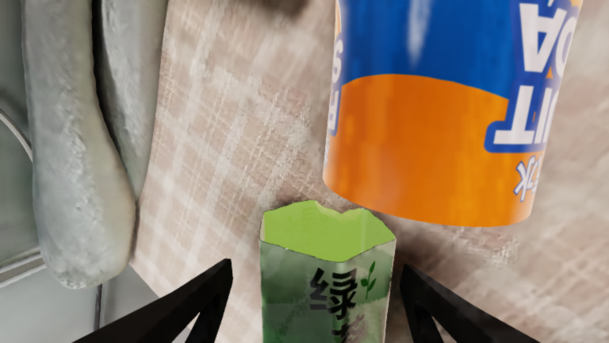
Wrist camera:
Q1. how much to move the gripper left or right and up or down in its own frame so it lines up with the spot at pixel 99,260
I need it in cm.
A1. To center the spot at pixel 99,260 on the tool axis, the gripper moves 18.2 cm left and 5.5 cm down.

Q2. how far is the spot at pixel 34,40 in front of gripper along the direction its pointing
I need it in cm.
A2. In the gripper's forward direction, the gap from the tips to the spot at pixel 34,40 measures 4.4 cm.

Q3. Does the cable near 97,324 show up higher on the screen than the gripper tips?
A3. No.

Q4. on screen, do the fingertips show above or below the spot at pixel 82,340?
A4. The fingertips appear above the spot at pixel 82,340 in the image.

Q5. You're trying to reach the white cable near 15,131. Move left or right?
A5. From the hand's current position, the white cable near 15,131 is to the left.

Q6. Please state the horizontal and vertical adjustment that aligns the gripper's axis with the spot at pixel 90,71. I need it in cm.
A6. To center the spot at pixel 90,71 on the tool axis, the gripper moves 13.0 cm left and 9.0 cm up.

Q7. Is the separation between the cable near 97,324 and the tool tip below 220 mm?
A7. No

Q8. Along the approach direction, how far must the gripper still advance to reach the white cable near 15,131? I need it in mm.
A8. The forward distance from the fingertips along the gripper's pointing direction to the white cable near 15,131 is 54 mm.

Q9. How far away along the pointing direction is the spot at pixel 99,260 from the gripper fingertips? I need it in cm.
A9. Along the gripper's pointing direction, the spot at pixel 99,260 lies ahead of the fingertips by 5.9 cm.

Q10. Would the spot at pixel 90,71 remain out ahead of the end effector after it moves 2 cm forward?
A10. Yes

